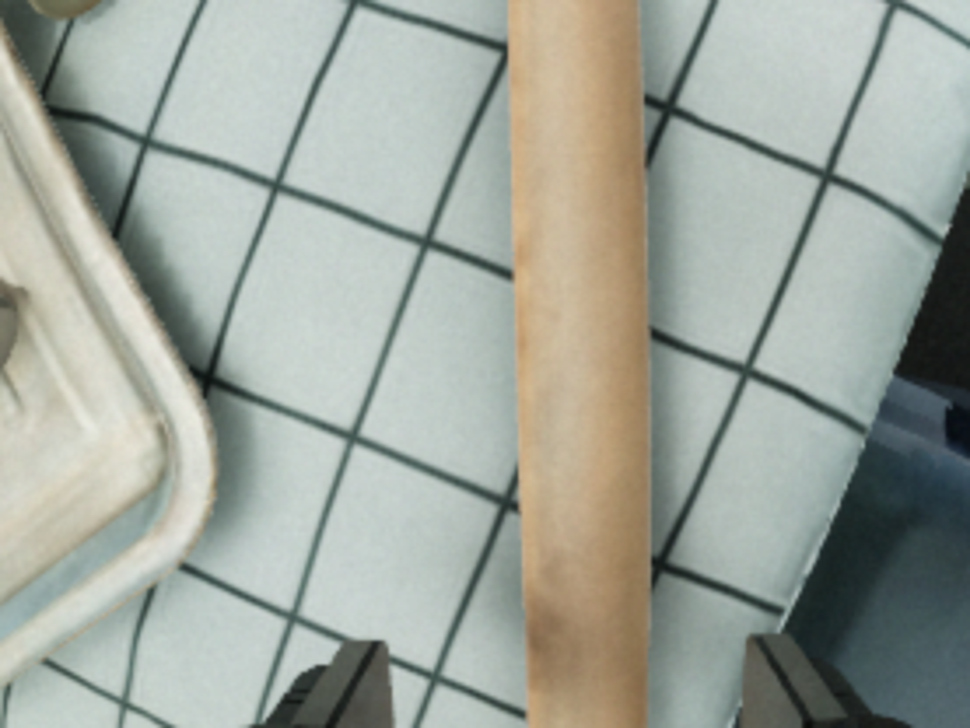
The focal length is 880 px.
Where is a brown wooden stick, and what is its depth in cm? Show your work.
Location: (586, 253)
Edge pixels: (515, 305), (647, 302)
Size in the image = sqrt((647 - 515)^2 + (305 - 302)^2) = 132 px
Actual size: about 2.6 cm
Depth = focal length * actual size / size in the image = 880 * 2.6 / 132 = 17.3 cm
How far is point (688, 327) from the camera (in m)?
0.188
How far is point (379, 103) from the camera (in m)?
0.183
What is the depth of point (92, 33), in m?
0.183
